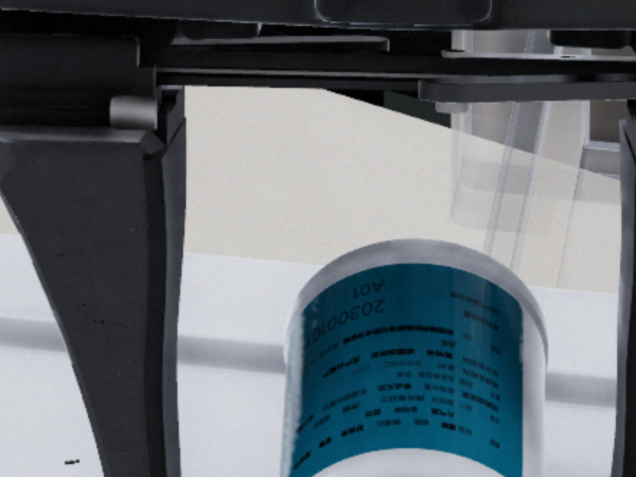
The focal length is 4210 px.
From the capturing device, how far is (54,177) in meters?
0.55

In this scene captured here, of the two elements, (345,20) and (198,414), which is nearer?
(345,20)

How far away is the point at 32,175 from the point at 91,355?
0.03 m

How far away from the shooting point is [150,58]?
0.57 m

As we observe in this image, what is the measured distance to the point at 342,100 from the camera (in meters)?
1.05

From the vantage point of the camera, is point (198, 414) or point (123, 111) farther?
point (198, 414)

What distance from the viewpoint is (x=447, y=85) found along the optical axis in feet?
1.77

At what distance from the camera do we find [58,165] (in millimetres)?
551

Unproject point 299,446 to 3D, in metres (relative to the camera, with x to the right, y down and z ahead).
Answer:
(-0.003, 0.028, 0.570)

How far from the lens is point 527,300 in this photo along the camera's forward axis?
59.1 centimetres

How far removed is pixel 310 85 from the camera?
572 mm

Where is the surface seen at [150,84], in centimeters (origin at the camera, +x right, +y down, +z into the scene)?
(-2.3, -2.1, 56.8)

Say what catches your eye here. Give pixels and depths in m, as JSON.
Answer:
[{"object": "white bottle", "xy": [462, 363], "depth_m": 0.572}]

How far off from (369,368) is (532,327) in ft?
0.10

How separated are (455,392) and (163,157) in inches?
2.02

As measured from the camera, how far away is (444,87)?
54.0cm

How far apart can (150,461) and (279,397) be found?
0.06m

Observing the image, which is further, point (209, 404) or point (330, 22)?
point (209, 404)
